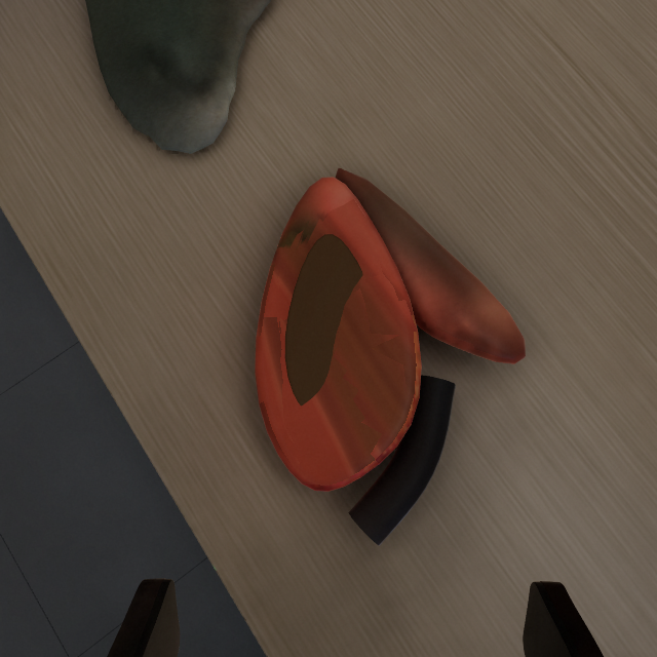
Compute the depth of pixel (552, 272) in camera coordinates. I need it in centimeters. roughly 26.3 centimeters
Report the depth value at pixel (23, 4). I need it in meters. roughly 0.303 meters
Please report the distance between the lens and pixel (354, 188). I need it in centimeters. roughly 24.0 centimeters
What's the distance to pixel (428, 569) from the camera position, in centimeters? roughly 23.2 centimeters
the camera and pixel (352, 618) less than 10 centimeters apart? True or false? false
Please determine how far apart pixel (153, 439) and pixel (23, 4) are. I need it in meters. roughly 0.259 meters
